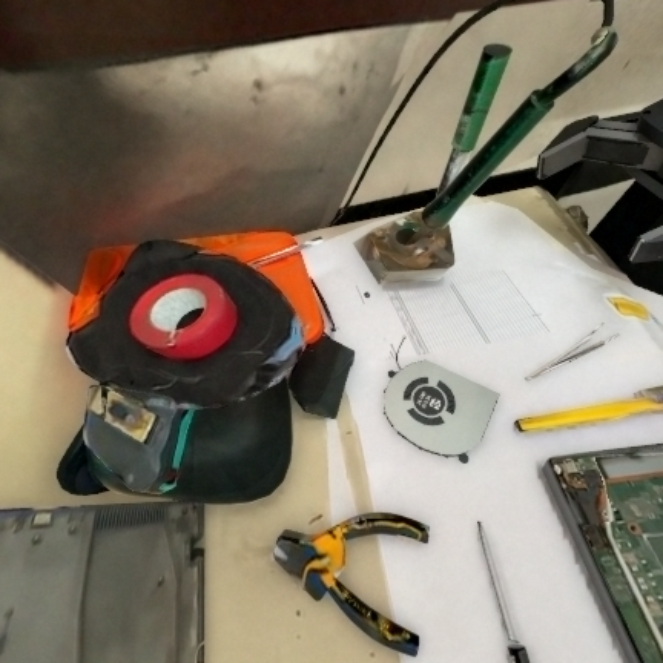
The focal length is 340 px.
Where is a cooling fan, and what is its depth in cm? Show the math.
Position in the image: (416, 405)
Edge pixels: (408, 441), (452, 371)
Apparent span = sqrt((452 - 408)^2 + (441 - 371)^2) = 83 px
Actual span: about 8.0 cm
Distance = focal length * actual span / apparent span = 340 * 8.0 / 83 = 32.8 cm
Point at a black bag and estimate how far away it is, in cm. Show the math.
Position in the image: (215, 471)
Edge pixels: (69, 446), (293, 439)
Apparent span = sqrt((293 - 69)^2 + (446 - 439)^2) = 224 px
Actual span: about 16.9 cm
Distance = focal length * actual span / apparent span = 340 * 16.9 / 224 = 25.7 cm
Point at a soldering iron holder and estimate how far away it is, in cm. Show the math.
Position in the image: (424, 253)
Edge pixels: (368, 270), (450, 234)
Apparent span = sqrt((450 - 368)^2 + (270 - 234)^2) = 90 px
Actual span: about 9.8 cm
Distance = focal length * actual span / apparent span = 340 * 9.8 / 90 = 37.0 cm
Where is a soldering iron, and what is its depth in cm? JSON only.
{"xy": [516, 123], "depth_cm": 22.1}
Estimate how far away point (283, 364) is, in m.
0.244
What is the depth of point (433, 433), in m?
0.303
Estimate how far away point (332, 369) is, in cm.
33.3
